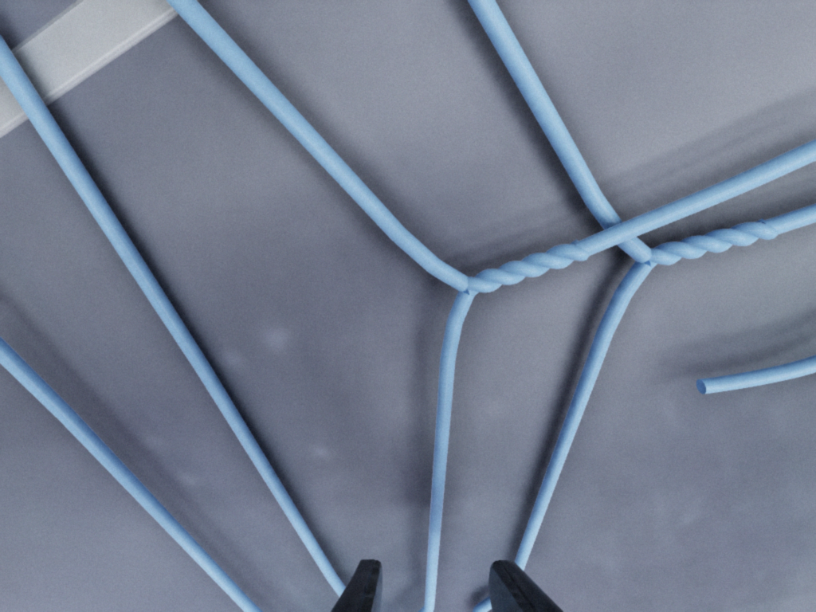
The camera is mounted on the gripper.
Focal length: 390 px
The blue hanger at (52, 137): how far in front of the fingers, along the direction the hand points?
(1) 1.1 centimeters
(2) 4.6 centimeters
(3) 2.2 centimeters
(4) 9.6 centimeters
(3)
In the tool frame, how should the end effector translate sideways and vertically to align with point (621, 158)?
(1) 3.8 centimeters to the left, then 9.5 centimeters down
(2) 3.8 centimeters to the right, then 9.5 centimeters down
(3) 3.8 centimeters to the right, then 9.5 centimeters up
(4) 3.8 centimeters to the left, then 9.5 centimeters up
(3)
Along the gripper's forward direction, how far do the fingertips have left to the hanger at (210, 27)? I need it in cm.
1.6 centimeters
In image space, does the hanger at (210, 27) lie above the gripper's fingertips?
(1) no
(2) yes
(2)
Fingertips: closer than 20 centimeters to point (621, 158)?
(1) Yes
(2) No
(1)
